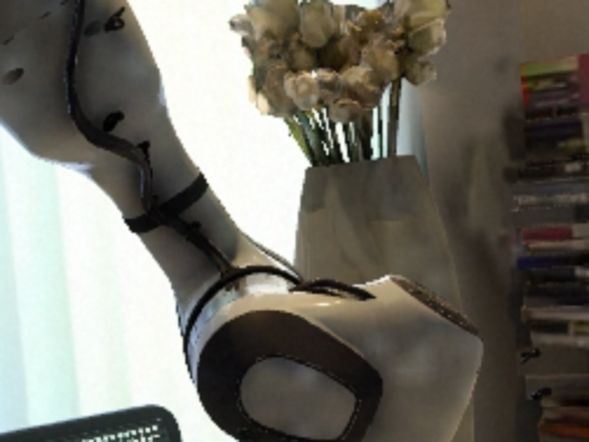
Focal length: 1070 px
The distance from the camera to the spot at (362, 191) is 45.9in.
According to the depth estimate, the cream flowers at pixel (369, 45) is 46.0in from the camera.
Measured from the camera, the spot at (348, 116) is 44.4in away.
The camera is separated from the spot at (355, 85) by 44.4in.
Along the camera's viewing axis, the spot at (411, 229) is 45.9in out.
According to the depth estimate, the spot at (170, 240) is 29.1in from the camera.
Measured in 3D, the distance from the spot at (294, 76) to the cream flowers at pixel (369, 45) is 4.1in.
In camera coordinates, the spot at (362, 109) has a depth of 45.4in.
